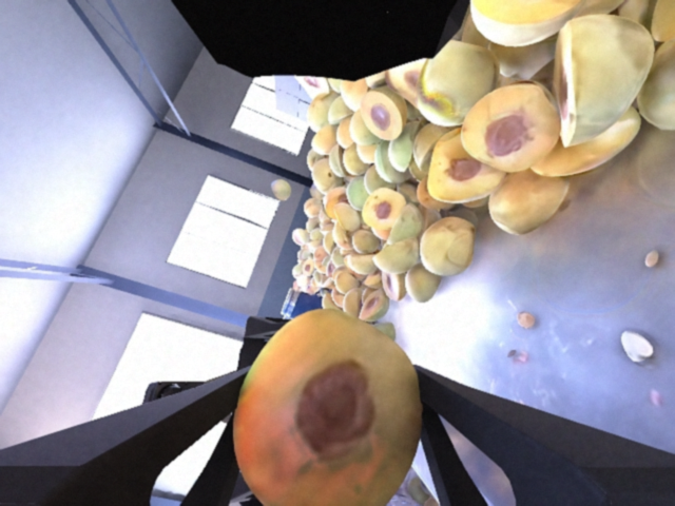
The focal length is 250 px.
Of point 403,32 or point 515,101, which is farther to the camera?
point 515,101

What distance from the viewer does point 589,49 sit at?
0.129 m

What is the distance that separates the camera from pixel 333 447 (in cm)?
8.6

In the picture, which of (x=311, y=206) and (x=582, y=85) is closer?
(x=582, y=85)

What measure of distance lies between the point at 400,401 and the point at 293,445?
40 millimetres

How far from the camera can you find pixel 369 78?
0.890ft

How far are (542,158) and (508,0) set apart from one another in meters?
0.103

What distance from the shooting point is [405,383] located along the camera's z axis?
0.314 ft

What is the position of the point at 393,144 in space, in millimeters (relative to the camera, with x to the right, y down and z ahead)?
(73, -139, 327)

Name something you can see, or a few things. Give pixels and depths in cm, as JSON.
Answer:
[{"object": "small white oval fragment", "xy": [634, 342], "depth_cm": 13.1}, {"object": "halved peach", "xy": [371, 310], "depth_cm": 44.8}]

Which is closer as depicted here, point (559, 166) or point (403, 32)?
point (403, 32)

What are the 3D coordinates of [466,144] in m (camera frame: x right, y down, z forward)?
(0.112, -0.093, 0.219)

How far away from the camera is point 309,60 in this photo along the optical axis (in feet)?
0.050

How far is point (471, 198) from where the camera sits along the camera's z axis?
0.254 metres

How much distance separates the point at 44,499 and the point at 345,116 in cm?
49.1

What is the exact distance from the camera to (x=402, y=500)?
0.649 m

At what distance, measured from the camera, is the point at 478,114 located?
0.196 metres
